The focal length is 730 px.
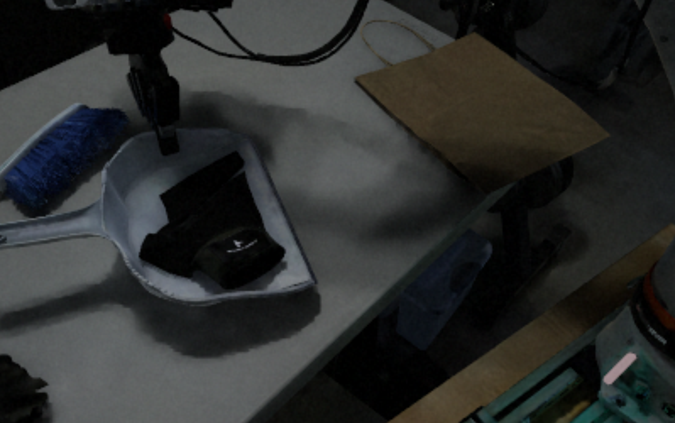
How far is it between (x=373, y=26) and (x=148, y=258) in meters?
0.622

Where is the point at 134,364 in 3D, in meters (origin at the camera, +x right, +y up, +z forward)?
(-0.208, -0.157, 0.770)

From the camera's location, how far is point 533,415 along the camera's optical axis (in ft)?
2.976

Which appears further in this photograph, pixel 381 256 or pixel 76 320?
pixel 381 256

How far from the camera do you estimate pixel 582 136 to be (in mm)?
1049

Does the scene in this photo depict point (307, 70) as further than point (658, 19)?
Yes

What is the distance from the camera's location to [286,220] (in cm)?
85.7

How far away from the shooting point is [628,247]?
6.971 feet

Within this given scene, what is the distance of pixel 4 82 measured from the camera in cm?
169.5

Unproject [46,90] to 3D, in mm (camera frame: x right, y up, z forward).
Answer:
(-407, 170, 1047)

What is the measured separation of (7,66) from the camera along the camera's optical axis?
241.4 centimetres

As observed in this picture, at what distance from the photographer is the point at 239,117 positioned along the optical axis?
3.426ft

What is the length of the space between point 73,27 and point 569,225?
70.86 inches

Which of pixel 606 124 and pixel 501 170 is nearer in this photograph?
pixel 501 170

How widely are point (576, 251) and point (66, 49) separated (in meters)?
1.776

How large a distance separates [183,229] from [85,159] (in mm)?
193

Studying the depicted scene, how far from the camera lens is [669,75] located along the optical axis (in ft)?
2.179
